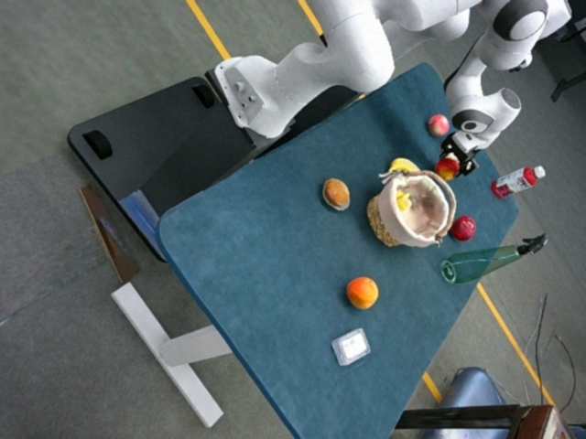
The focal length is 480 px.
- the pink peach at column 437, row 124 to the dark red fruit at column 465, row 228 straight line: 0.38 metres
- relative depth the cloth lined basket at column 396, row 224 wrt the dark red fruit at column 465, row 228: -0.29 metres
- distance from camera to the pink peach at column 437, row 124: 1.65 metres
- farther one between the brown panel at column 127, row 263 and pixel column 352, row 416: the brown panel at column 127, row 263
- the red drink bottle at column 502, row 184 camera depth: 1.80 metres
